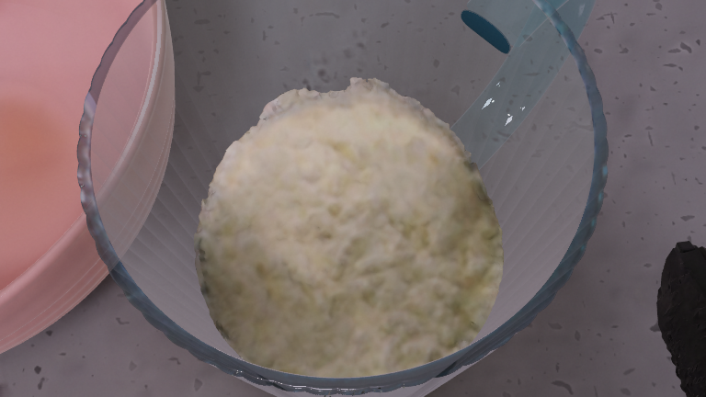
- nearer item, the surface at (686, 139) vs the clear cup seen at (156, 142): clear cup seen at (156, 142)
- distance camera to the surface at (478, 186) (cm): 17.6
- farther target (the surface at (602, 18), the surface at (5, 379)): surface at (602, 18)
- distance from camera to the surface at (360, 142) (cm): 17.2
